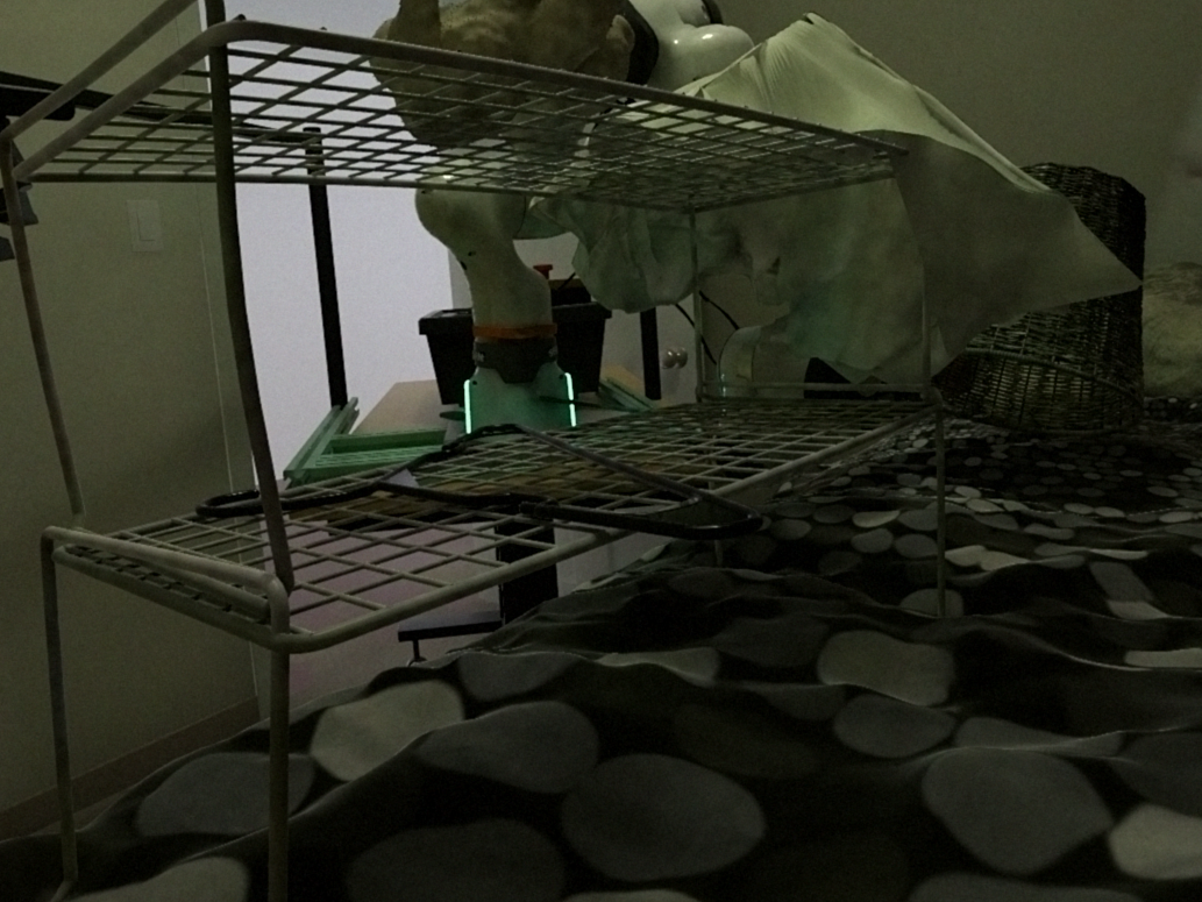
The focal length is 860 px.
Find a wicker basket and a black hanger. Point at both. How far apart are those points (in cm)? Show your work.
Wicker basket: at (1076, 326), depth: about 92.1 cm
Black hanger: at (692, 526), depth: about 31.8 cm
Gap across the image: about 51.3 cm
Depth gap = 92.1 - 31.8 = 60.3 cm
Distance = sqrt(gap across the image^2 + depth gap^2) = sqrt(51.3^2 + 60.3^2) = 79.2 cm
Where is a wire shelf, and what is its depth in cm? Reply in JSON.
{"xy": [203, 45], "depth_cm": 25.6}
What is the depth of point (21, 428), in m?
1.747
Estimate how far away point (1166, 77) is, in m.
1.719
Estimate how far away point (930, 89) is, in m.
2.011
